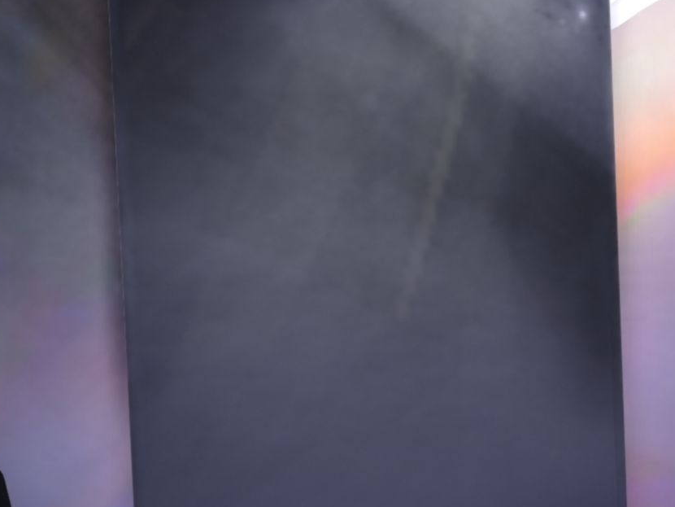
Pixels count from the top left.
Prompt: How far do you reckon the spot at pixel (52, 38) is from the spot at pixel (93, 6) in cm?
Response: Best guess: 0.9 centimeters.

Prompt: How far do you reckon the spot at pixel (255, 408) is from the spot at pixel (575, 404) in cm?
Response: Best guess: 5.0 centimeters.

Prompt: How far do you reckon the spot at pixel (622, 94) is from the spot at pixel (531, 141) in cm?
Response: Best guess: 3.4 centimeters.

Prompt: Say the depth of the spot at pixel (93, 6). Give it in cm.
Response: It's about 16.2 centimeters away.

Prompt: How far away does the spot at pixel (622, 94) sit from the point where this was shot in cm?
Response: 16.5 centimeters, roughly.

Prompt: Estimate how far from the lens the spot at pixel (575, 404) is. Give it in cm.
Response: About 14.3 centimeters.

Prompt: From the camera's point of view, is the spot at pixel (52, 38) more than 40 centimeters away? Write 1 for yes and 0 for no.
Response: 0

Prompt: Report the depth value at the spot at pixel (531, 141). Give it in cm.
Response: Close to 14.1 centimeters.

